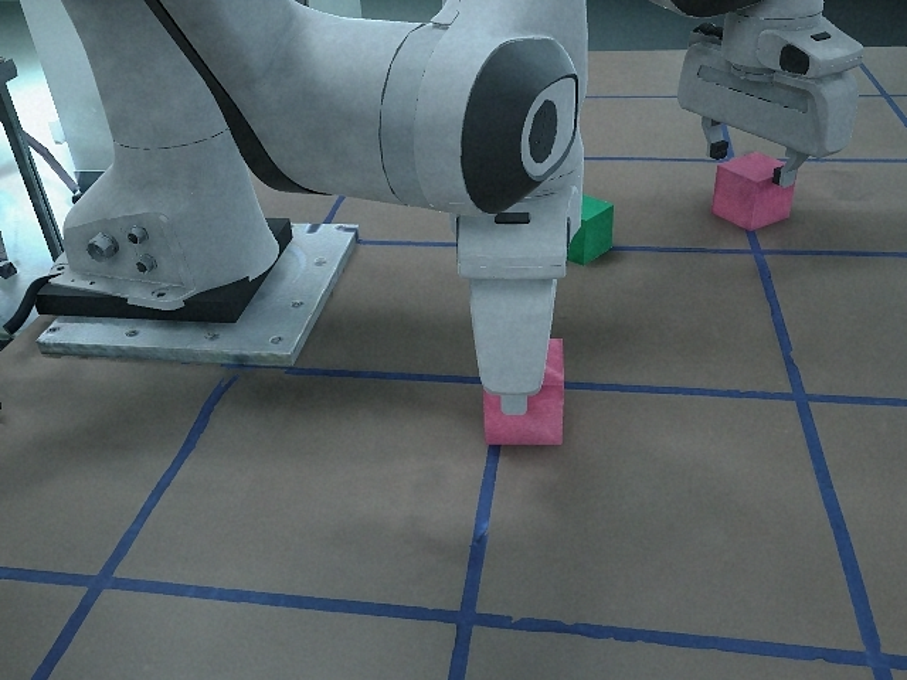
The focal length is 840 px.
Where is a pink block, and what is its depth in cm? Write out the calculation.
Position in the image: (770, 203)
Edges: (714, 184), (792, 197)
Size in the image = √((792 - 714)² + (197 - 184)²) = 79 px
Physical size ≈ 8.3 cm
Depth = focal length × physical size / size in the image = 840 × 8.3 / 79 = 88.3 cm
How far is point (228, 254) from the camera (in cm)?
79.3
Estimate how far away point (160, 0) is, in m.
0.36
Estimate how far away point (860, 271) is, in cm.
83.0
